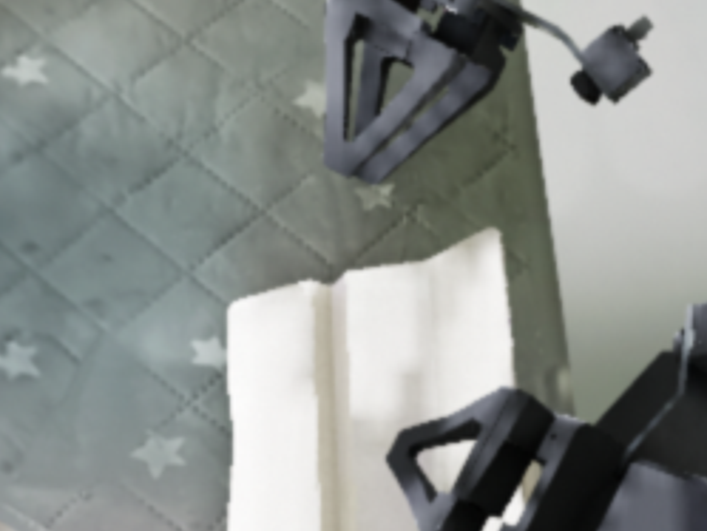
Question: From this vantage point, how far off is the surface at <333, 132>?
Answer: 0.861 meters

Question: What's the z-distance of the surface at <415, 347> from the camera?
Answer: 0.850 meters

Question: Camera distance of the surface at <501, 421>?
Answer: 0.683 meters

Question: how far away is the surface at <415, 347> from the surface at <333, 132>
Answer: 0.106 meters

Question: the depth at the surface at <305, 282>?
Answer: 0.875 meters

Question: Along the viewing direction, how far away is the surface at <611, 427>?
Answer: 1.298 meters

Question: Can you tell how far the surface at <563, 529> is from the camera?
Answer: 0.674 meters

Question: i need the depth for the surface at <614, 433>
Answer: 1.295 meters

